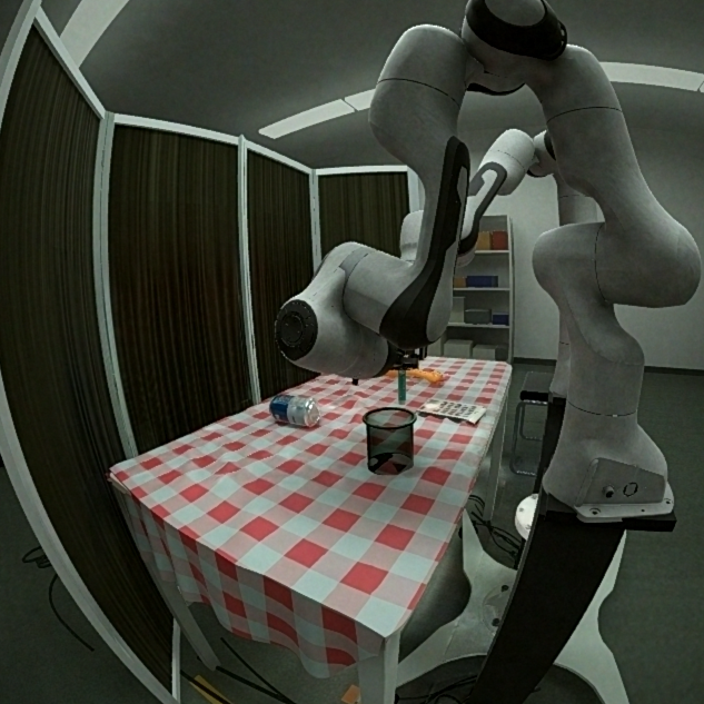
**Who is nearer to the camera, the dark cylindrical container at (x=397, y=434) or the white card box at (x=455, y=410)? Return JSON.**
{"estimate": "dark cylindrical container"}

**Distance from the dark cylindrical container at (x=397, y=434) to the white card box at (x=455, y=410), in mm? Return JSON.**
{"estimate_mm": 310}

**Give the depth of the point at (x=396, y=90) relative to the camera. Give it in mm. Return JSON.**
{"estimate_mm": 318}

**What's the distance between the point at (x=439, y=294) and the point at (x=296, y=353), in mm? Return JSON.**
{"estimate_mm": 174}

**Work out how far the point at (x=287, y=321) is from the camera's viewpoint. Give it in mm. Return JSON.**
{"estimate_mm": 403}

